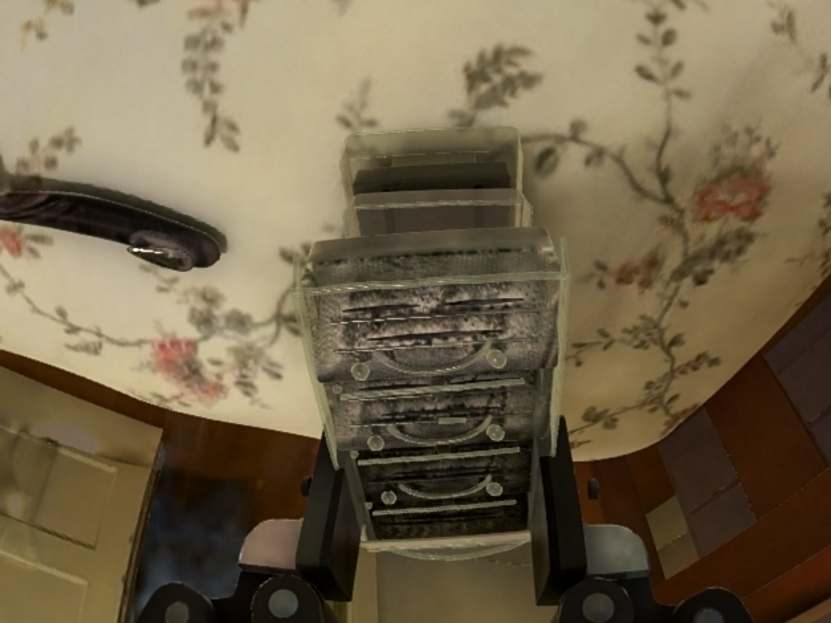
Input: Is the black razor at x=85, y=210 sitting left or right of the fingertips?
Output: That's left.
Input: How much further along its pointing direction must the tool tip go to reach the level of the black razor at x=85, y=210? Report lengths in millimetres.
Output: 47 millimeters in the pointing direction.
